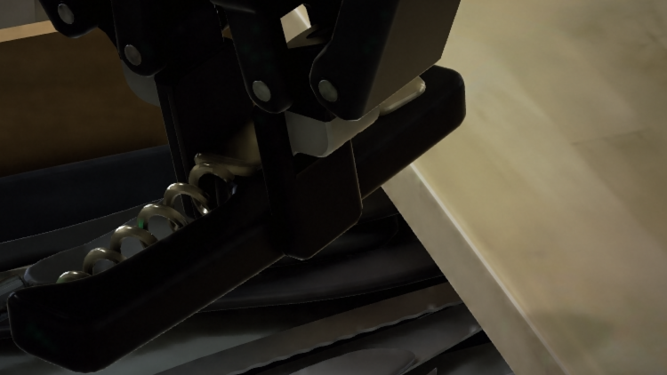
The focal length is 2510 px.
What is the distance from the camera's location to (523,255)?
62.5 cm

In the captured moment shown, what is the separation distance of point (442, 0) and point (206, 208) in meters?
0.08

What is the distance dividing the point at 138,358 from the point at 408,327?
0.328ft

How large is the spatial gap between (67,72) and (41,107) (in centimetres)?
1.7

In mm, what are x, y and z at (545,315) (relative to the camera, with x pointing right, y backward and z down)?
(51, -602, 31)

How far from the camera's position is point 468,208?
64.6 centimetres

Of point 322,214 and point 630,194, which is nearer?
point 322,214

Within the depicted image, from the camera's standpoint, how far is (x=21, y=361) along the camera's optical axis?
3.024 feet

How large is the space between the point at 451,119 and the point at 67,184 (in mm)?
428

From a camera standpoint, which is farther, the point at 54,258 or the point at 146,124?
the point at 146,124

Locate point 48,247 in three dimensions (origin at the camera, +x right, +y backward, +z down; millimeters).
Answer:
(-106, -931, 22)

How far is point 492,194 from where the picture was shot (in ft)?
2.14

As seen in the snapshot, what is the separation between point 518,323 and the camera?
0.61 metres

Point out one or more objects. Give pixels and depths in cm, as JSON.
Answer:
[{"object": "knife", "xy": [395, 305], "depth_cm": 92.1}, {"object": "black corkscrew", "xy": [156, 299], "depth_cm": 50.9}]

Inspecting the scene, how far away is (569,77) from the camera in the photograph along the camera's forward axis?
70.4 centimetres

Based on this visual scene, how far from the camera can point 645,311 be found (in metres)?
0.60

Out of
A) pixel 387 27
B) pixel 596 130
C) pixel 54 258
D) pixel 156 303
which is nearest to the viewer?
pixel 387 27

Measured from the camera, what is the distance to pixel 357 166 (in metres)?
0.55
